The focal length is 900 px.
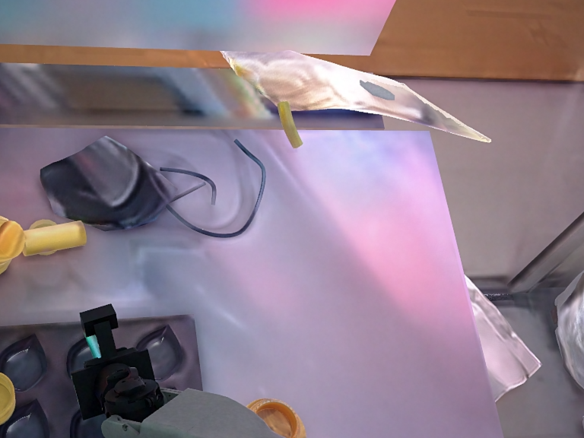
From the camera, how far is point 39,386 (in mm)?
1264

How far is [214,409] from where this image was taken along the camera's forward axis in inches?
39.39

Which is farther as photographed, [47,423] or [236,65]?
[236,65]

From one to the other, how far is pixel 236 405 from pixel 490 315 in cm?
110.3

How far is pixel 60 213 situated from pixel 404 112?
2.005 feet

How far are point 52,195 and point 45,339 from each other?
241 mm

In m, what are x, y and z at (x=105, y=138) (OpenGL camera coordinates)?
(-0.310, 0.133, -1.482)

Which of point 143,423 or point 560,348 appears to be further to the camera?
point 560,348

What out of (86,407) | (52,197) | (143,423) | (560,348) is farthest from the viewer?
(560,348)

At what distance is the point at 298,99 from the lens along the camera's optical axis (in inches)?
63.59

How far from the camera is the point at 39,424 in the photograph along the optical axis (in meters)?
1.258

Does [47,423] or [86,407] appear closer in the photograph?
[86,407]

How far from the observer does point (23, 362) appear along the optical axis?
129.5cm

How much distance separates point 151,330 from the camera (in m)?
1.342

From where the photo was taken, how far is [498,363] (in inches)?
75.28

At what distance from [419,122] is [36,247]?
68.7 centimetres

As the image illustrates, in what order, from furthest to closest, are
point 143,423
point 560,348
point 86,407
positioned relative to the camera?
point 560,348, point 86,407, point 143,423

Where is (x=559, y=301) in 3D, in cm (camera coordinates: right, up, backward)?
(71.0, -21.9, -238.7)

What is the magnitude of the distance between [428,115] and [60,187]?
2.068 ft

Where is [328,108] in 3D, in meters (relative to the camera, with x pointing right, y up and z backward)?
(0.065, 0.200, -1.622)

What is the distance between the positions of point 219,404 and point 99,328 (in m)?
0.211

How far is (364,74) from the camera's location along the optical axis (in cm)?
156.6

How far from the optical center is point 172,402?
101.8cm
